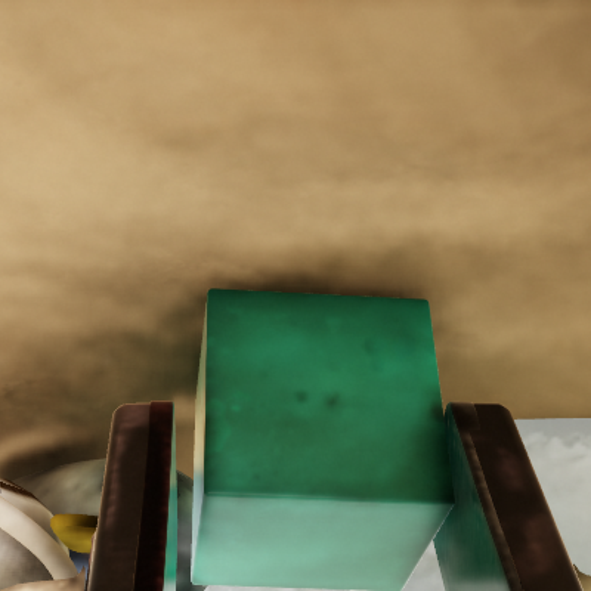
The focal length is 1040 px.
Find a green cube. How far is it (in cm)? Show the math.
Location: (282, 410)
Opposite edges: (195, 436), (447, 445)
Size in pixels = √((447 - 195)² + (445 - 436)²) = 252 px
Real size ≈ 3.0 cm
Distance from the camera = focal length × real size / size in pixels = 1040 × 3.0 / 252 = 12.4 cm
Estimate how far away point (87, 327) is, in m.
0.142
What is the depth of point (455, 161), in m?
0.112
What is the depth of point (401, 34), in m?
0.097
